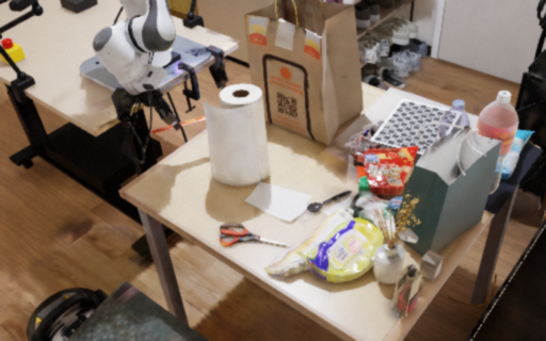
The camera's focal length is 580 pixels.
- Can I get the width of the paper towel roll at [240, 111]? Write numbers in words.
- Sixteen centimetres
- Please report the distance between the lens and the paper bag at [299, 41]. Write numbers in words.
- One hundred sixty-four centimetres
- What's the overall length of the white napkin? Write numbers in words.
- Seventeen centimetres
